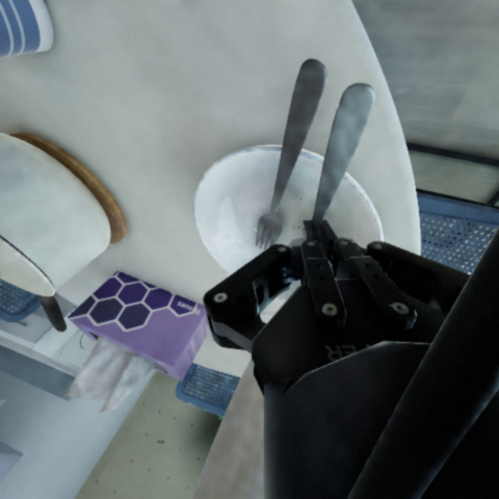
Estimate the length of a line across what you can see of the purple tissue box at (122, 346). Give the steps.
Actual span ~ 23.0 cm
Edge pixels: (81, 330), (186, 373)
Span in pixels = sqrt((186 - 81)**2 + (373 - 330)**2) = 113 px
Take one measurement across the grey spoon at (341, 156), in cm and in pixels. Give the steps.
Actual span ~ 1.4 cm
Edge pixels: (325, 151), (351, 160)
Span in pixels = sqrt((351 - 325)**2 + (160 - 151)**2) = 28 px
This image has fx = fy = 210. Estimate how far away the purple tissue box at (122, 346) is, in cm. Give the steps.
Distance from the camera = focal length * actual span / span in pixels = 210 * 23.0 / 113 = 42.7 cm
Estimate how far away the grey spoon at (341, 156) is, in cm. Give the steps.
Distance from the camera = focal length * actual span / span in pixels = 210 * 1.4 / 28 = 10.5 cm
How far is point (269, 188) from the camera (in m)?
0.21
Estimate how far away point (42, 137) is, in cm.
27.4
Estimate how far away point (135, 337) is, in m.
0.40
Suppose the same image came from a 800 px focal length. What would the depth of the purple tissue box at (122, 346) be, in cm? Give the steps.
Distance from the camera = focal length * actual span / span in pixels = 800 * 23.0 / 113 = 162.8 cm
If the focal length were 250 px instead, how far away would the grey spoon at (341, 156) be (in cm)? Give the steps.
Distance from the camera = focal length * actual span / span in pixels = 250 * 1.4 / 28 = 12.5 cm
